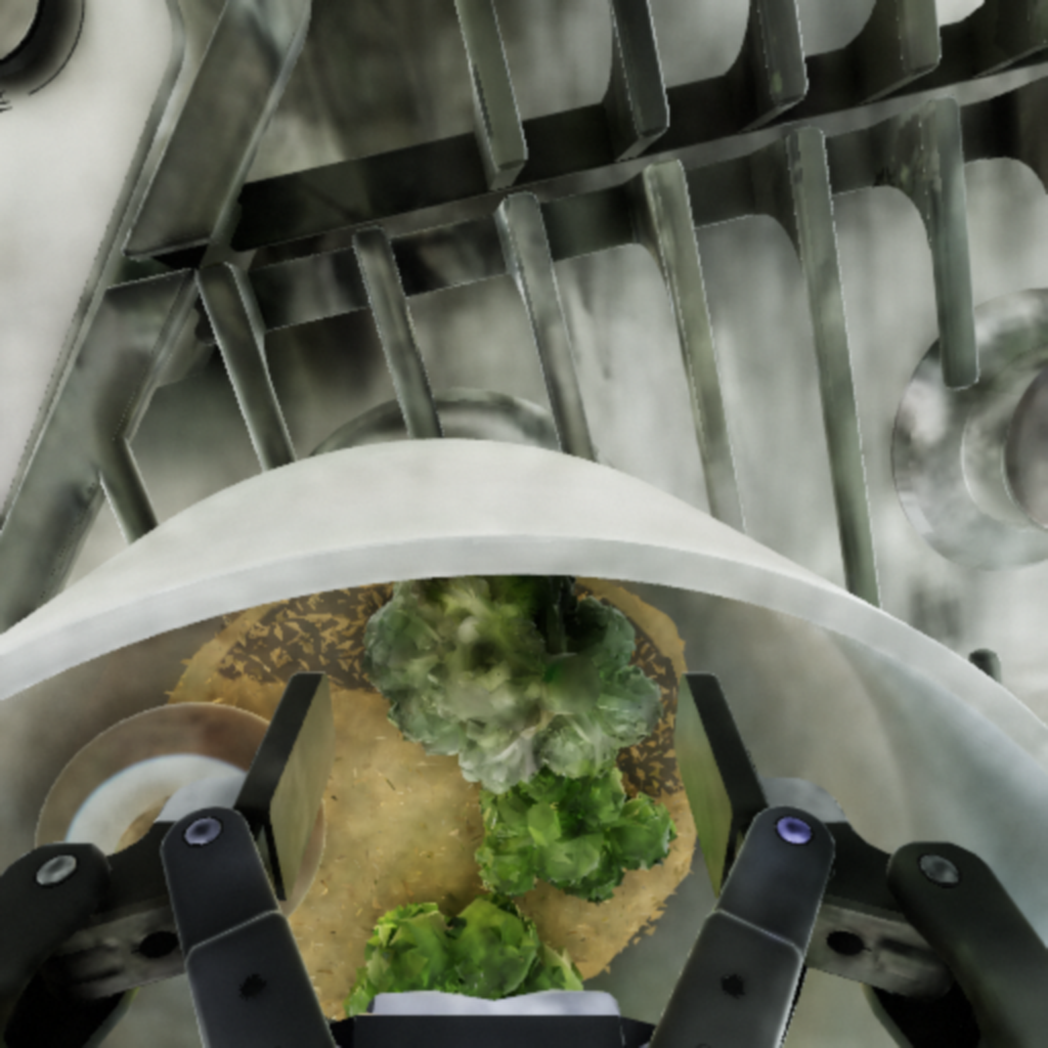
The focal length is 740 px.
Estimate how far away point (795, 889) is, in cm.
10.0
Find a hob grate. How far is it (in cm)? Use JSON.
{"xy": [60, 490], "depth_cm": 16.8}
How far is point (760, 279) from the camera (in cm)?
24.7
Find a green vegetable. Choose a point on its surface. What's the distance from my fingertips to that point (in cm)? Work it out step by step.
Where the fingertips would meet: at (503, 690), depth ≈ 16.2 cm
Green vegetable: at (500, 635), depth ≈ 15.3 cm
Ahead = object depth - fingertip depth = 15.3 - 16.2 = -0.9 cm
Right of the fingertips ≈ 0.0 cm
Down from the fingertips ≈ -1.3 cm
Total distance = √(ahead² + right² + down²) = √((-0.9)² + 0.0² + (-1.3)²) = 1.6 cm
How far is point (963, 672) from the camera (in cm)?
8.0
